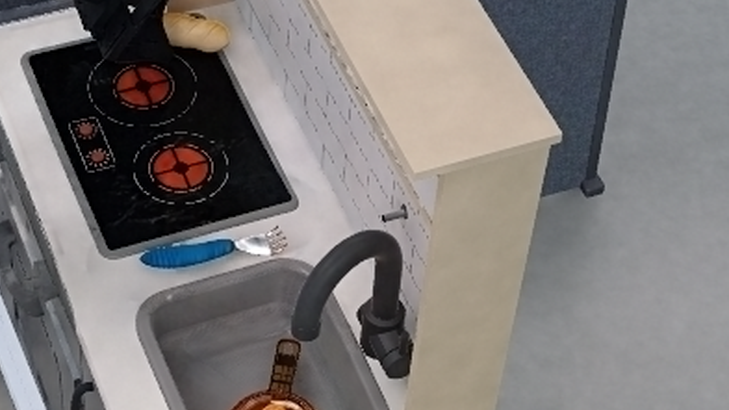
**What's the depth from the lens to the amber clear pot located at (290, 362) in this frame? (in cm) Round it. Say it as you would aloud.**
One hundred seventy-six centimetres.

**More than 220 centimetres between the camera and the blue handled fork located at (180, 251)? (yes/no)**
No.

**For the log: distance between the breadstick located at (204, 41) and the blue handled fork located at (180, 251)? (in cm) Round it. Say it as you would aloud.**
Twenty-seven centimetres.

